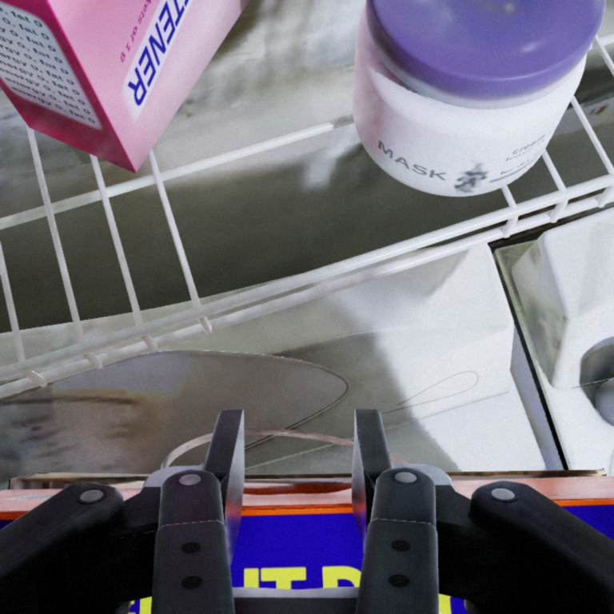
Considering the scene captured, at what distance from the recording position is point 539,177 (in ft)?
4.261

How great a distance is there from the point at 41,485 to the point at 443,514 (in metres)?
0.278

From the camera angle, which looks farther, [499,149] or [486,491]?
[499,149]

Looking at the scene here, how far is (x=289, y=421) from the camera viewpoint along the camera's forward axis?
580 mm

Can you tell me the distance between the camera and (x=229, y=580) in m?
0.109

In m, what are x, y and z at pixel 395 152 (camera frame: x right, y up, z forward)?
(0.040, 0.069, 0.325)

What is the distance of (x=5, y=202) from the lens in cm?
80.8

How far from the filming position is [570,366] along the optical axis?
60.6 cm

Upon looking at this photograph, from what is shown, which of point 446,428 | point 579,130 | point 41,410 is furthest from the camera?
point 579,130

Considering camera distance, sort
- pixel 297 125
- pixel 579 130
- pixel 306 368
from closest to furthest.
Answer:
pixel 306 368, pixel 297 125, pixel 579 130

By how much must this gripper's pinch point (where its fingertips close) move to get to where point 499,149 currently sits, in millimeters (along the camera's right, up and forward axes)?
(82, 102, 111)

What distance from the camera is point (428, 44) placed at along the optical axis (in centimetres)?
27.0

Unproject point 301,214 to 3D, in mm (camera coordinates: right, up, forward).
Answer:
(-9, 140, 1101)

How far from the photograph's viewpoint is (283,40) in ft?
2.350

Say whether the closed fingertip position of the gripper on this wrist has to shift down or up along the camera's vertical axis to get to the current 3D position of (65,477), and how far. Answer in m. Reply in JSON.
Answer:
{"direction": "down", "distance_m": 0.046}

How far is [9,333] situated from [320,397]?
9.16 inches

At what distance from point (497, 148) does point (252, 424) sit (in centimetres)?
33.5

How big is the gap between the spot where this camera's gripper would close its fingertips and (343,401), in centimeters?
39.2

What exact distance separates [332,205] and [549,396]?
0.565 metres

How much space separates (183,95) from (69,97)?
0.229 ft

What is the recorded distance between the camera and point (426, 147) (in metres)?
0.308

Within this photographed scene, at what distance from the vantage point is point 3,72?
0.317 meters

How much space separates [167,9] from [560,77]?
0.168 meters

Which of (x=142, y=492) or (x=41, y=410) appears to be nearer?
(x=142, y=492)

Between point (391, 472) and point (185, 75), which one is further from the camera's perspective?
point (185, 75)

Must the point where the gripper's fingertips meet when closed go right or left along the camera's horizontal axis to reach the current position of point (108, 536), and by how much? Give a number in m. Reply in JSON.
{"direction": "left", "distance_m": 0.036}

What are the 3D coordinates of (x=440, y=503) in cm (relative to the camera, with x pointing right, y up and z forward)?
(2.7, -4.0, 14.7)
